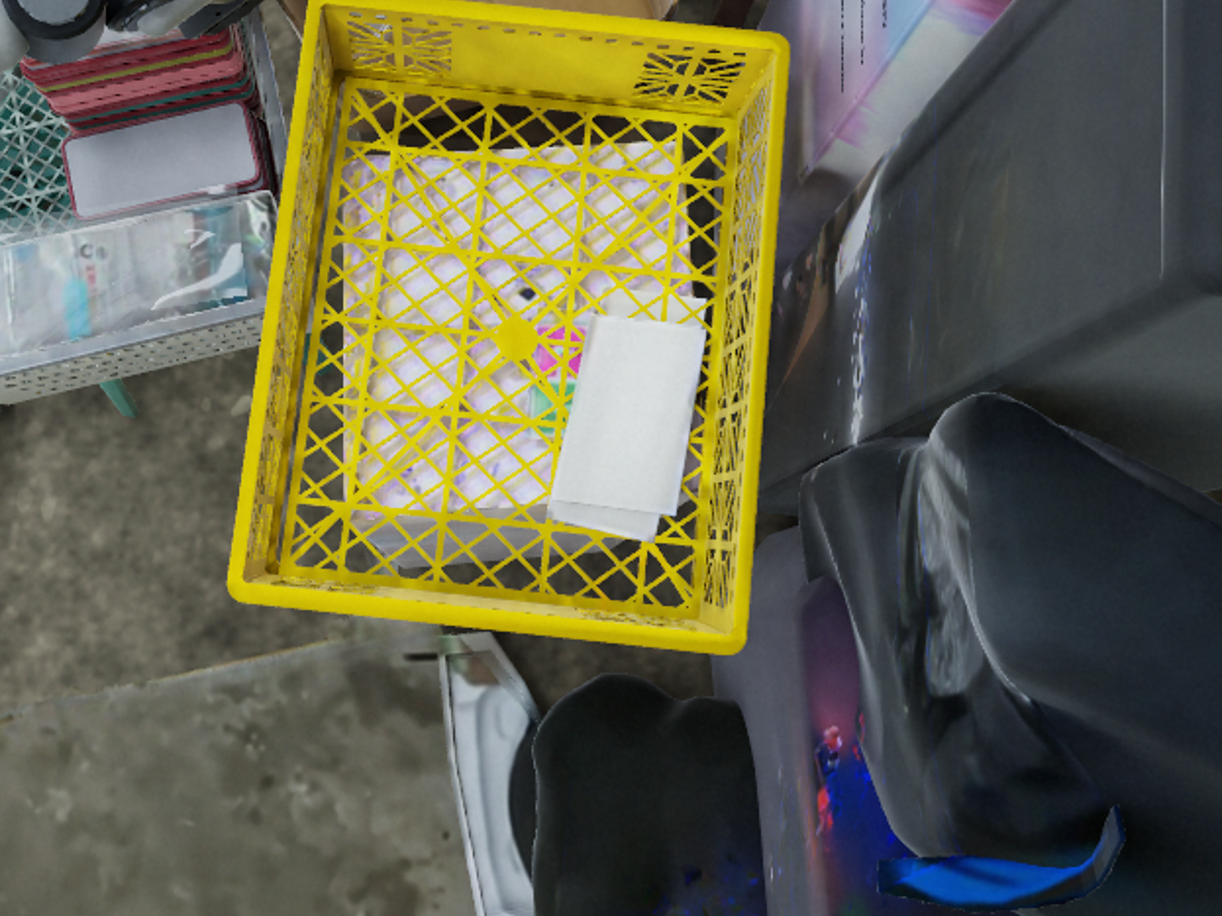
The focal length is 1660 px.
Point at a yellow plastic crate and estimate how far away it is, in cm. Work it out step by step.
Location: (483, 65)
Edges: (484, 629), (550, 10)
Size in pixels = sqrt((550 - 484)^2 + (629 - 10)^2) = 623 px
True size ≈ 40.1 cm
Depth = focal length * true size / size in pixels = 1660 * 40.1 / 623 = 106.8 cm
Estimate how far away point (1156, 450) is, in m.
1.189
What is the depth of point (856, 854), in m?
1.339
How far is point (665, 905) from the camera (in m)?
1.686
